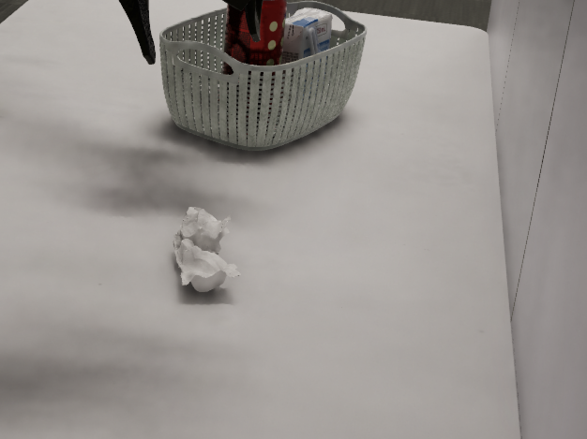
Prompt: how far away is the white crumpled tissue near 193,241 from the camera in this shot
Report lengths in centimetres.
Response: 98.7cm.

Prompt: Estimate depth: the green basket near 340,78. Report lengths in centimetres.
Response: Estimated at 126.4cm.

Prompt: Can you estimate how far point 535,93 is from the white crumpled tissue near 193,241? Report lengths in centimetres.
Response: About 30.2cm apart.

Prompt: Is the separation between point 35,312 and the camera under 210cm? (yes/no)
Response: Yes.

